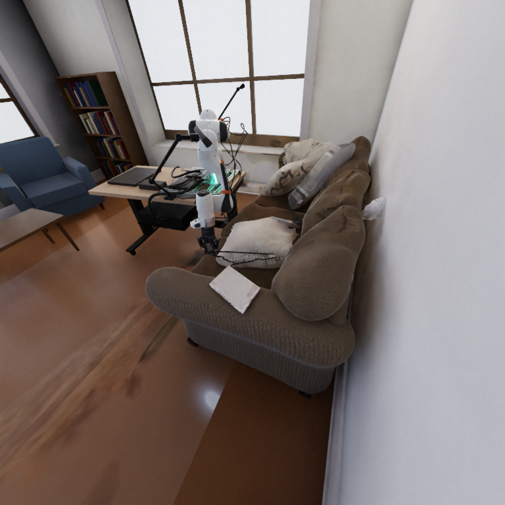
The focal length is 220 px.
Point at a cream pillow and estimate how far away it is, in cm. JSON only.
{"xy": [288, 183], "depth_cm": 182.2}
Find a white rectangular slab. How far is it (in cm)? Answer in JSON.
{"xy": [229, 290], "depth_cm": 85.3}
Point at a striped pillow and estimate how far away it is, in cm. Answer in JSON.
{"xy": [296, 196], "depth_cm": 179.5}
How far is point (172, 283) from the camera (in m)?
0.93
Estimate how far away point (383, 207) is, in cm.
108.3
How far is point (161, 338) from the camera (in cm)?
153.6
